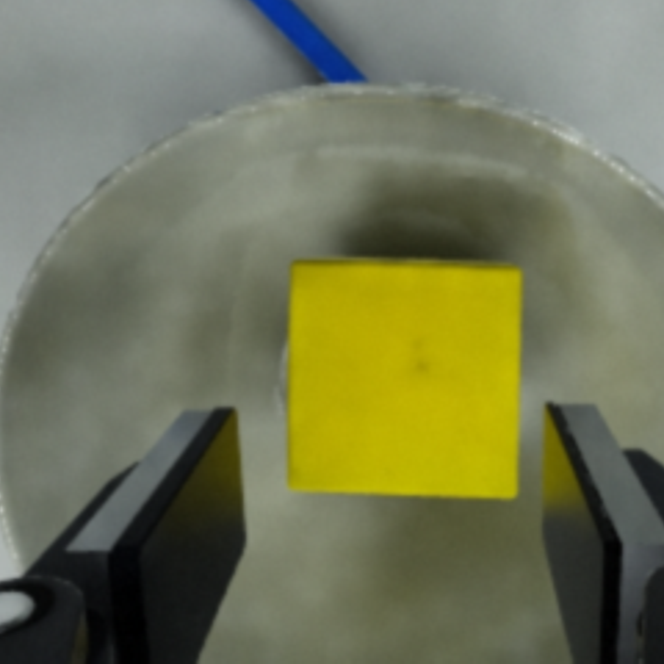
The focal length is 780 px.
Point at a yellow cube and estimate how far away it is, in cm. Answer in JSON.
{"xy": [397, 327], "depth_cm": 16.5}
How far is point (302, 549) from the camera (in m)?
0.216
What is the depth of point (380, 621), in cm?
20.6
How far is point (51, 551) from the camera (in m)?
0.079
